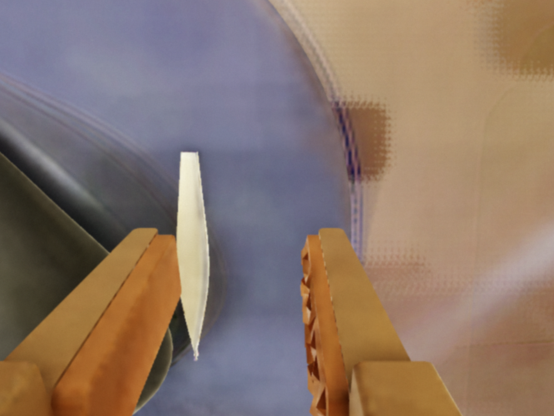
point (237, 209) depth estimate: 11.7 cm
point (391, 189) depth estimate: 11.7 cm
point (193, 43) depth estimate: 10.3 cm
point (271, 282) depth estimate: 12.4 cm
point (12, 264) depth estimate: 9.4 cm
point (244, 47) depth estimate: 10.3 cm
